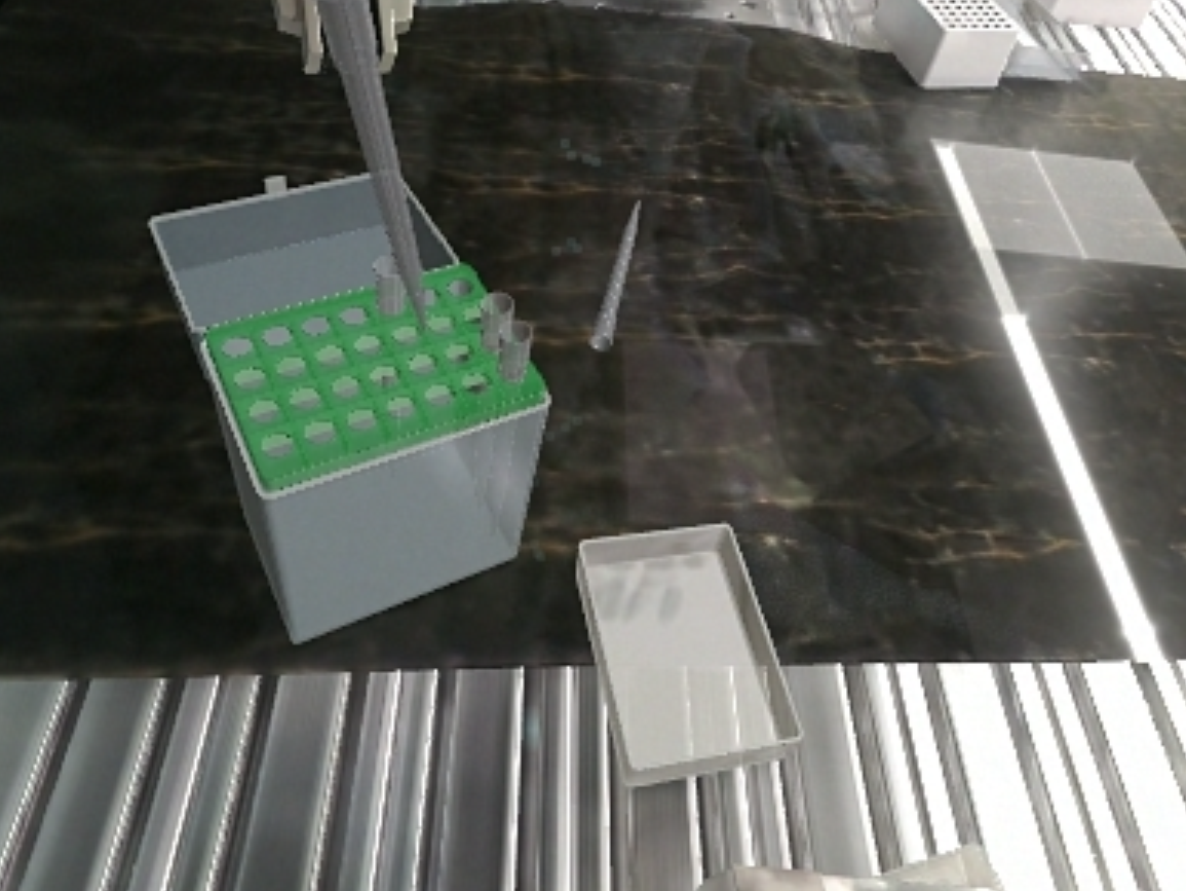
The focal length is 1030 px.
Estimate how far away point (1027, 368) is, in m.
0.688
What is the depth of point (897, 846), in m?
0.460
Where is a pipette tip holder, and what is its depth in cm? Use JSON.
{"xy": [257, 346], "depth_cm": 42.4}
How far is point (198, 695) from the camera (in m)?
0.458
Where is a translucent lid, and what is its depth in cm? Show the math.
Pixel: (719, 685)
Endpoints: (661, 530), (715, 770)
Size in pixels = sqrt((715 - 661)**2 + (770 - 530)**2) = 246 px
Physical size ~ 11.9 cm
Distance from the camera = focal length * physical size / size in pixels = 1030 * 11.9 / 246 = 49.8 cm
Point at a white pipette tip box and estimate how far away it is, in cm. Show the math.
Pixel: (944, 50)
Endpoints: (874, 29), (1068, 29)
Size in pixels = 1068 - 874 = 194 px
Physical size ~ 18.5 cm
Distance from the camera = focal length * physical size / size in pixels = 1030 * 18.5 / 194 = 98.2 cm
